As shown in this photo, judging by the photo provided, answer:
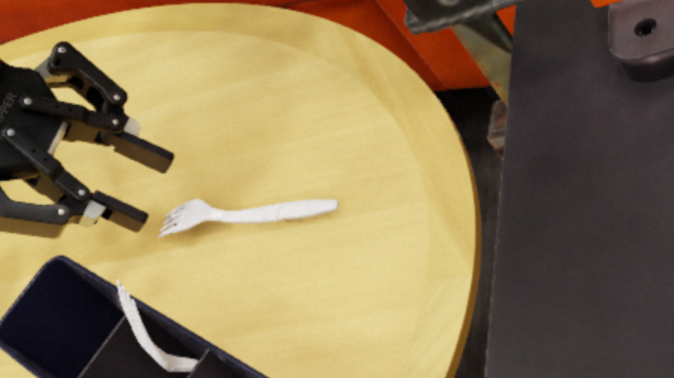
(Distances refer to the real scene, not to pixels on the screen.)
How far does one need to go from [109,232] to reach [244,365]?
1.186ft

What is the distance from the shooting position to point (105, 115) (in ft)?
2.544

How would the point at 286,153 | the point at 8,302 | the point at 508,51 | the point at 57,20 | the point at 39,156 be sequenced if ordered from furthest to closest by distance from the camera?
the point at 57,20 > the point at 8,302 > the point at 286,153 > the point at 39,156 > the point at 508,51

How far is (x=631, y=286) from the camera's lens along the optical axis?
1.059 ft

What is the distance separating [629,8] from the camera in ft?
1.222

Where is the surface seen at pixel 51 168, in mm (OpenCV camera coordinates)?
(-179, -13, 742)

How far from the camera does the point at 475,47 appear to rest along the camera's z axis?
424 mm

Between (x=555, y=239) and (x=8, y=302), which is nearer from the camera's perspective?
(x=555, y=239)

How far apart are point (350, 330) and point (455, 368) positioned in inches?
3.05

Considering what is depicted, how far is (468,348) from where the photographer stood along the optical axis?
132.8 cm

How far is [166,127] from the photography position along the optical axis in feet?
2.976

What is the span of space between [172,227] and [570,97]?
0.468 metres

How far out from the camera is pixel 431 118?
736 millimetres

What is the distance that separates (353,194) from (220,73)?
0.221 meters

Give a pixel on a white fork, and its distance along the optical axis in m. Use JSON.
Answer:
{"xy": [195, 214], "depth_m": 0.794}

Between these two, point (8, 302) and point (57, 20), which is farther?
point (57, 20)

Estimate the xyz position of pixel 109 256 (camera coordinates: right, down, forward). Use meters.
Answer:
(-0.163, 0.049, 0.848)

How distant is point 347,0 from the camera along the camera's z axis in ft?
4.170
